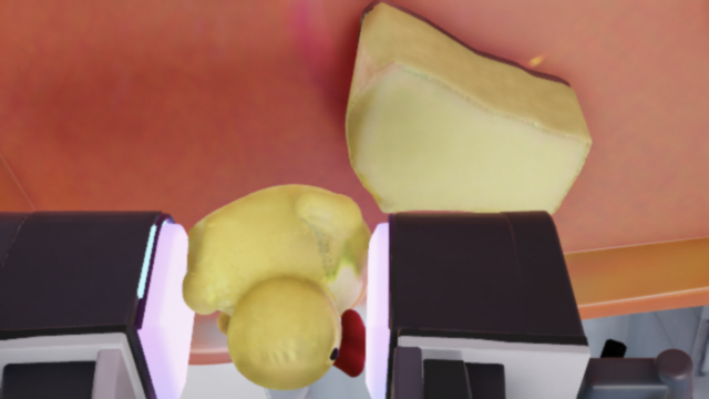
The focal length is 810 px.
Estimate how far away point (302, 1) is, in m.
0.193
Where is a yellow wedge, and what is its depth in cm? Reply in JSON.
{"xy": [443, 96], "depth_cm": 18.4}
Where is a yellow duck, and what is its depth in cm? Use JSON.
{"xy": [276, 329], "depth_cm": 11.9}
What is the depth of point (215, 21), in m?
0.197
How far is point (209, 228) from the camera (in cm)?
12.7
